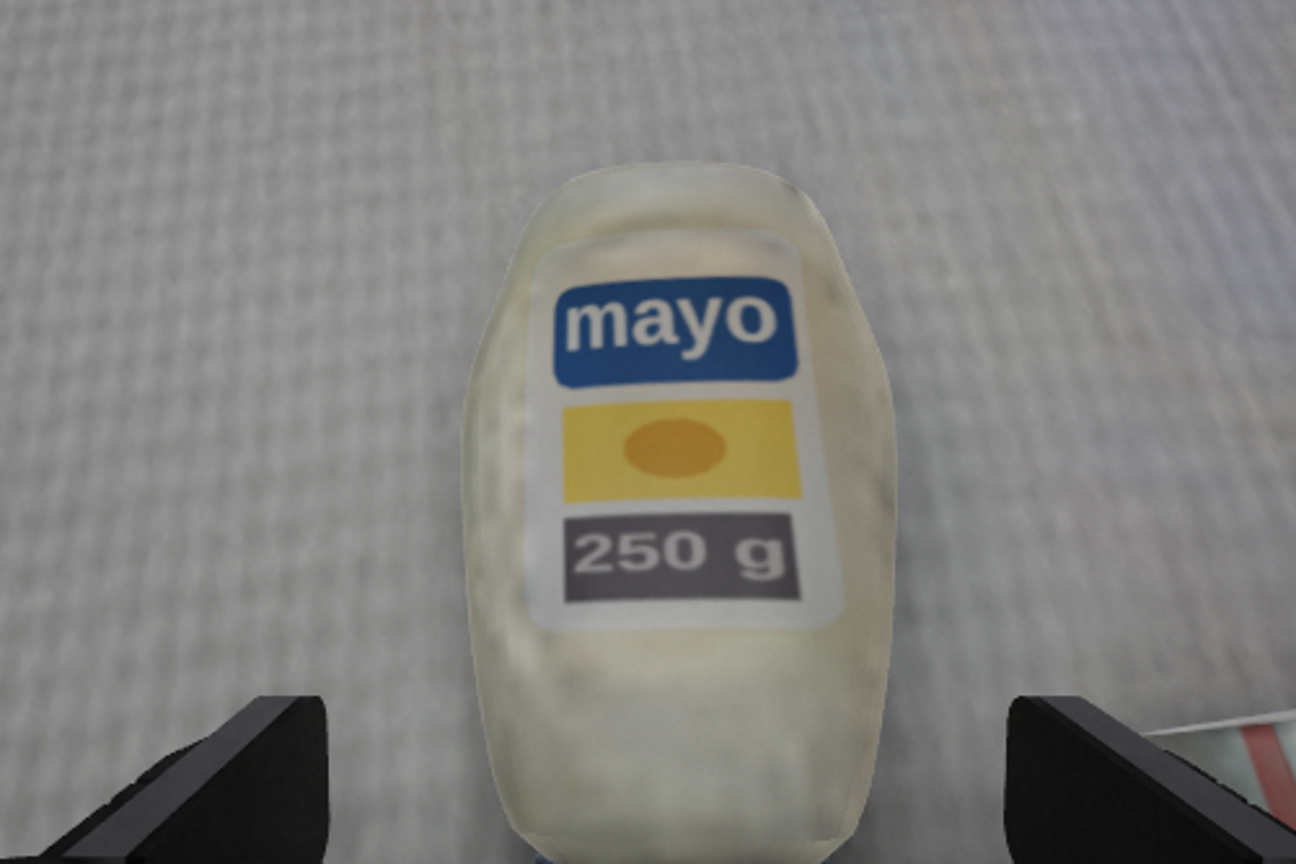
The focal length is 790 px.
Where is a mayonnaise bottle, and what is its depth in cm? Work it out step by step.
Position in the image: (743, 407)
Endpoints: (463, 517), (896, 517)
Apparent size = 896 − 463 = 433 px
Real size ≈ 7.0 cm
Distance = focal length × real size ÷ apparent size = 790 × 7.0 ÷ 433 = 12.8 cm
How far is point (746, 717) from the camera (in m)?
0.109
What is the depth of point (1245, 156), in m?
0.190
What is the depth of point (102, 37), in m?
0.213
